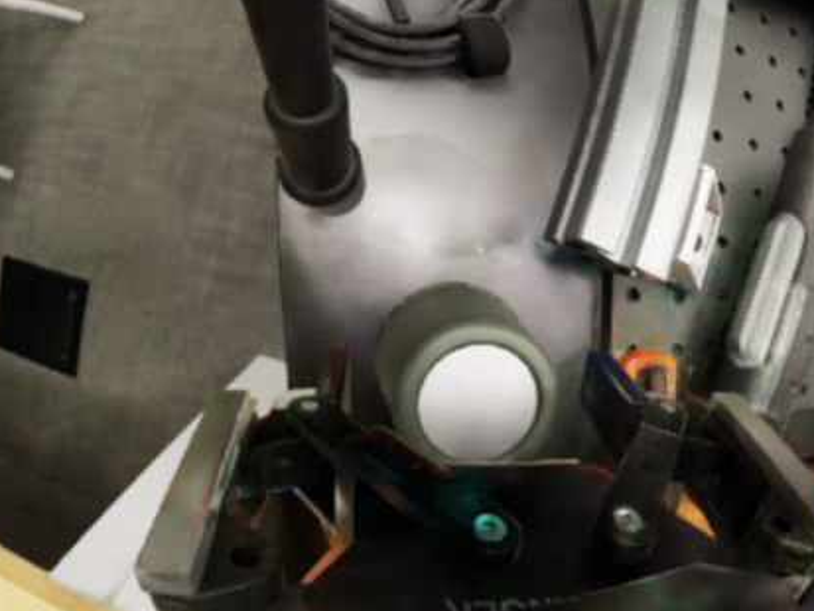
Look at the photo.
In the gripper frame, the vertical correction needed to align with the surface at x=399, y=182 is 6 cm up.
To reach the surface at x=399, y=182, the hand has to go left.
